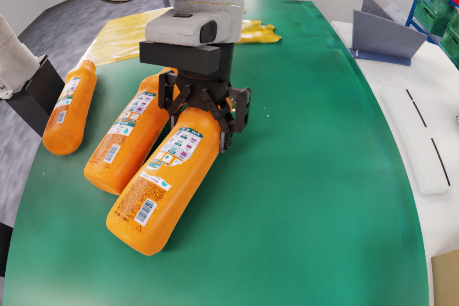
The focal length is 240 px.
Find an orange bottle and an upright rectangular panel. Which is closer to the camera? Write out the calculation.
Orange bottle: at (167, 185), depth ≈ 29.6 cm
Upright rectangular panel: at (391, 45), depth ≈ 45.1 cm
Comparison: 29.6 < 45.1
Closer: orange bottle
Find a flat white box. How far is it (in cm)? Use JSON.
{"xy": [427, 159], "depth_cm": 32.0}
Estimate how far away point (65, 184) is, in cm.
41.2
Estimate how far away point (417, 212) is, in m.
0.290
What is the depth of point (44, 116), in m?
0.620
